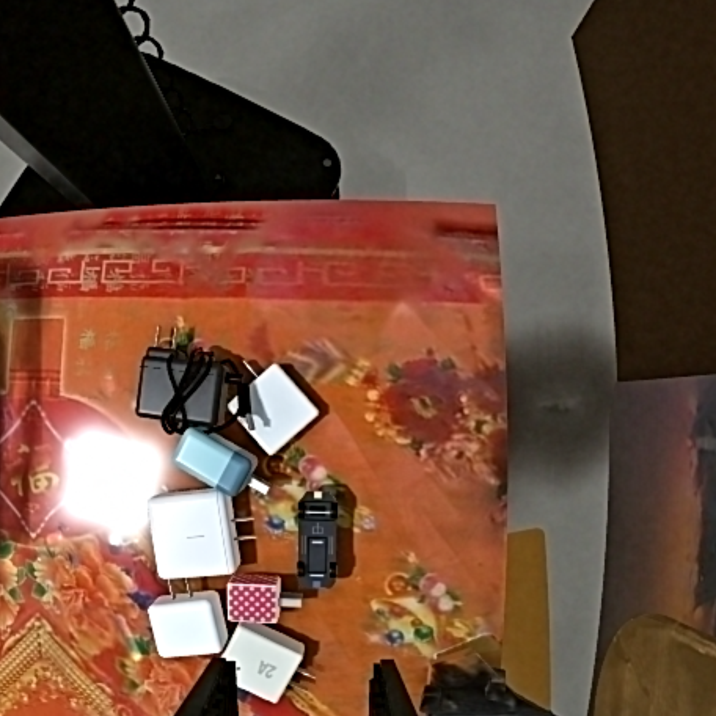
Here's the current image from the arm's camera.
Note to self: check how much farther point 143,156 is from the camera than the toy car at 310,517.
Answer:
22.4 centimetres
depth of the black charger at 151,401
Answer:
36.1 centimetres
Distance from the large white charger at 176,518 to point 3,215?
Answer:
70.9 centimetres
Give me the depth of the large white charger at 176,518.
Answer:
35.6 centimetres
